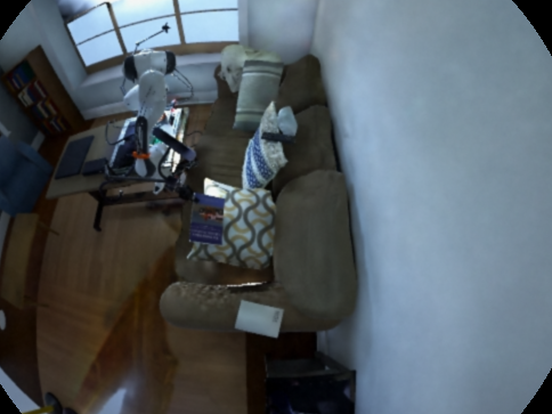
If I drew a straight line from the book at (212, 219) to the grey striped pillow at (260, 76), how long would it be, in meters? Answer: 1.21m.
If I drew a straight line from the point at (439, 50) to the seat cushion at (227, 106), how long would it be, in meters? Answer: 1.68m.
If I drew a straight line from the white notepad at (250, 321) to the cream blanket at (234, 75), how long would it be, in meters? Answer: 1.79m.
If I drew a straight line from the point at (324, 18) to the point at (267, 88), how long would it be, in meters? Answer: 0.77m.
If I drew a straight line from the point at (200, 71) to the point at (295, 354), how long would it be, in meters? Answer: 2.87m.
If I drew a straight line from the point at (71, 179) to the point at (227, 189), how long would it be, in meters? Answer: 1.18m.
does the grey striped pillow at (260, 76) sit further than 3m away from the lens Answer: Nope.
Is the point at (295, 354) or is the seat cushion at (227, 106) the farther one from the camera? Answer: The seat cushion at (227, 106).
